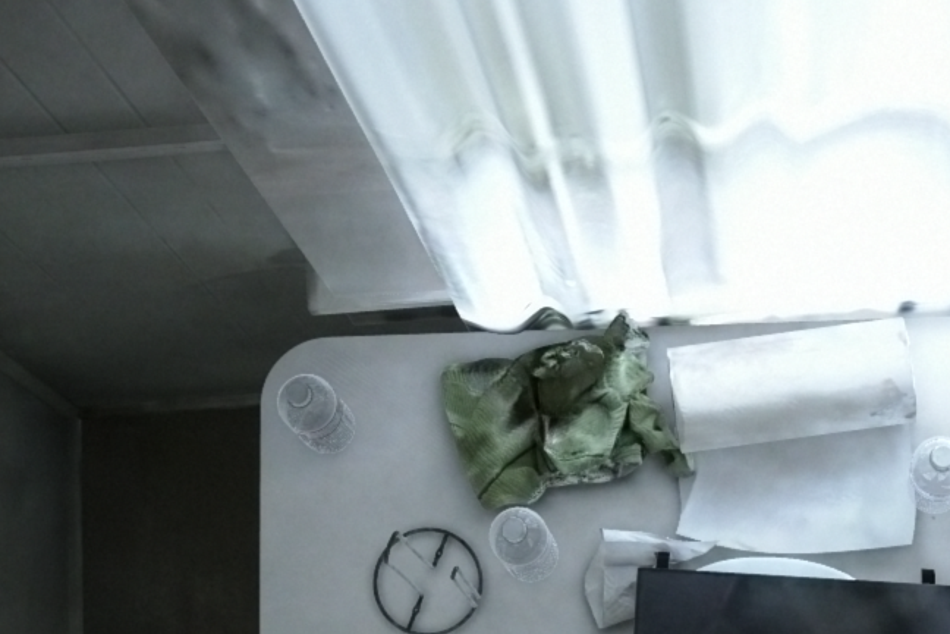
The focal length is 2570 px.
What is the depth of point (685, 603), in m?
2.73
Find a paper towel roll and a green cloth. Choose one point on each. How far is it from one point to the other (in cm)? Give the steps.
Paper towel roll: pixel (774, 427), depth ≈ 287.9 cm
Green cloth: pixel (591, 396), depth ≈ 291.5 cm
Offset in the image plane ≈ 21.0 cm
Depth offset = 291.5 − 287.9 = 3.6 cm
Distance = √(offset in the image plane² + depth offset²) = √(21.0² + 3.6²) = 21.3 cm
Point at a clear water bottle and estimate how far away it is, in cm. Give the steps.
Pixel: (518, 559)
Edges: (500, 560), (548, 528)
Size in pixels = √((548 − 500)² + (560 − 528)²) = 58 px
Actual size ≈ 6.3 cm
Depth = focal length × actual size / size in pixels = 2570 × 6.3 / 58 = 279.2 cm
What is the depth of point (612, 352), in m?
2.93
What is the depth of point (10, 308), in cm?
318.3
